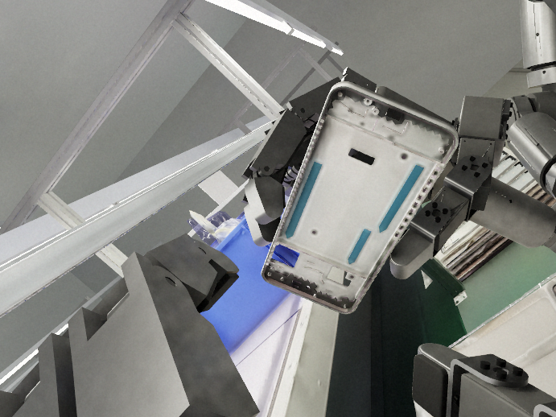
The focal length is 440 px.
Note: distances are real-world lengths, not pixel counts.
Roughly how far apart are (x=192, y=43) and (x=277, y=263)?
971 millimetres

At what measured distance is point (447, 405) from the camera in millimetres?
178

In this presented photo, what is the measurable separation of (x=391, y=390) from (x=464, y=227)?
51.6cm

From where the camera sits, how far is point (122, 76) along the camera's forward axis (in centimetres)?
121.5

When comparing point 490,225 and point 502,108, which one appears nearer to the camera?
point 502,108

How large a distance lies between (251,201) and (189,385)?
230 millimetres

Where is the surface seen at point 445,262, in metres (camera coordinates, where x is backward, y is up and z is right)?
(-1.242, -0.160, 0.493)

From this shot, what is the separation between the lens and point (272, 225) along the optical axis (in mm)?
324

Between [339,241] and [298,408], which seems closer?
[339,241]

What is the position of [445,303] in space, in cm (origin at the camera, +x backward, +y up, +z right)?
(-124.1, -28.0, 49.1)

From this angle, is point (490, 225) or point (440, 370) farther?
point (490, 225)

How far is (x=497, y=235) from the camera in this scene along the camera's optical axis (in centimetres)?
118.2

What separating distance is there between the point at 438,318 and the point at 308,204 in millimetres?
1076

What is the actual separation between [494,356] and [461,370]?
1.6 centimetres

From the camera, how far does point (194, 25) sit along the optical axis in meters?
1.136

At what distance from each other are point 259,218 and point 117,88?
3.490 ft

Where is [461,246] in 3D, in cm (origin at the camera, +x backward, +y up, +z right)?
(-122.5, -11.2, 53.5)

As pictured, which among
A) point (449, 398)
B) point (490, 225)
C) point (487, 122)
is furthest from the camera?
point (490, 225)

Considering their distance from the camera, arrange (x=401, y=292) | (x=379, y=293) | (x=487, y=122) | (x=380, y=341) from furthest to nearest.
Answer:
(x=379, y=293), (x=401, y=292), (x=380, y=341), (x=487, y=122)

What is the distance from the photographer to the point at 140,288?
107 mm

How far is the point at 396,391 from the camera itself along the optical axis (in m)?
1.131

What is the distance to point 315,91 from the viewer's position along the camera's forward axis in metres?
0.327

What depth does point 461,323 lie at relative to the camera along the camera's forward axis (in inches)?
43.70
